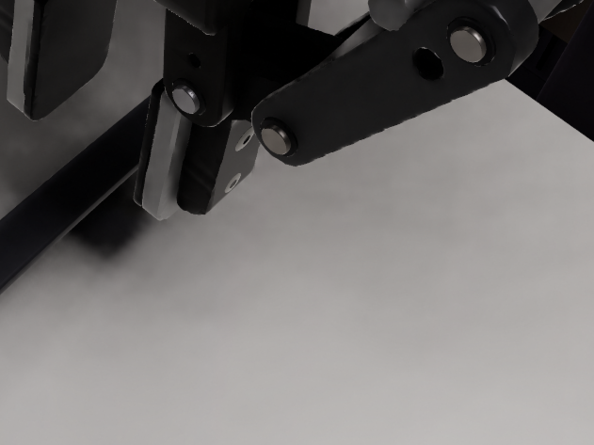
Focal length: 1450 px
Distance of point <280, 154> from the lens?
22.7 centimeters
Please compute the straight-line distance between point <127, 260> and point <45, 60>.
5.2 centimeters
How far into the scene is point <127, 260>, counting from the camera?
29.7 centimeters
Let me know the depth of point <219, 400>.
28.5 centimeters
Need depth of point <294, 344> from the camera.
29.5 centimeters
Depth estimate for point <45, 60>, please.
26.2 centimeters
